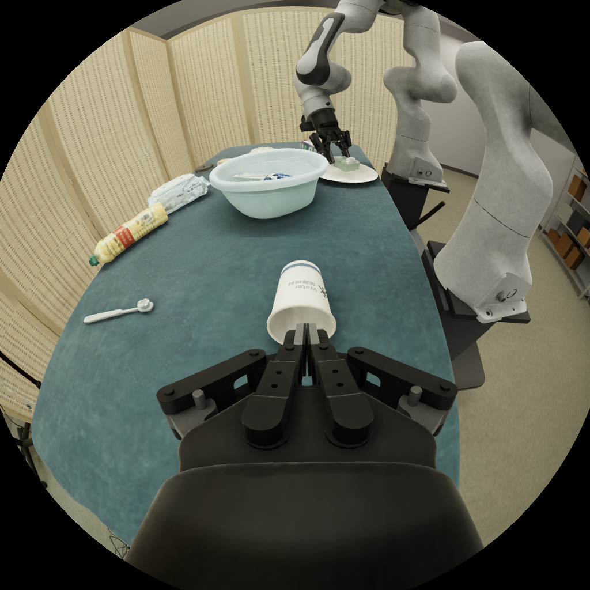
the pale aqua basin located at (288, 196) z distance from camera: 0.38 metres.
depth of the yellow bottle located at (128, 230): 0.39 metres.
lens-to-spot at (106, 250) distance: 0.36 metres.
